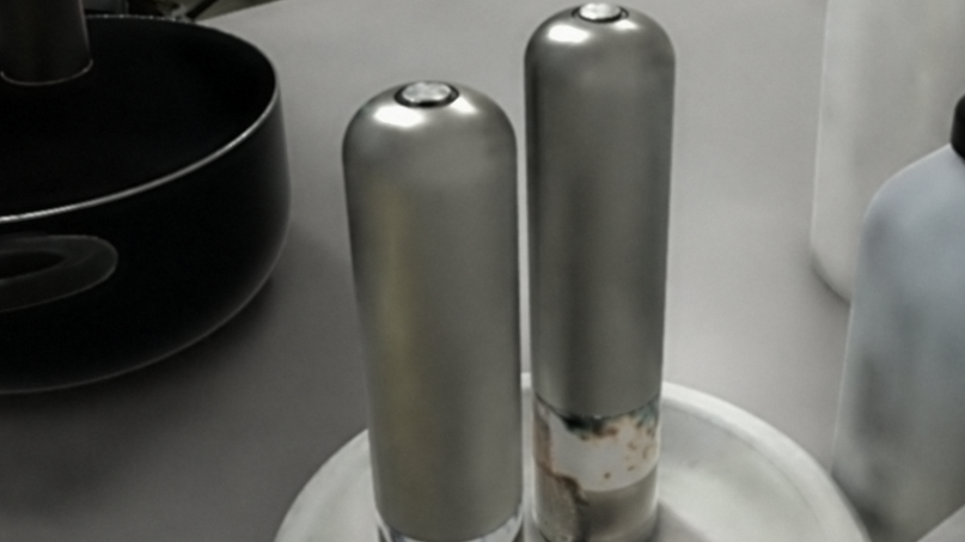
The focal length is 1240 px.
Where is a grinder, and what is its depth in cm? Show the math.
Location: (578, 455)
Edge pixels: (532, 467), (657, 472)
Size in pixels = √((657 - 532)² + (472 - 467)²) = 125 px
Physical size ≈ 4.9 cm
Distance from the camera = focal length × physical size / size in pixels = 1240 × 4.9 / 125 = 48.6 cm
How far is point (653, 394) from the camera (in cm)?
46.1
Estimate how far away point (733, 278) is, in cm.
66.8
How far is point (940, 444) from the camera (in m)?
0.445
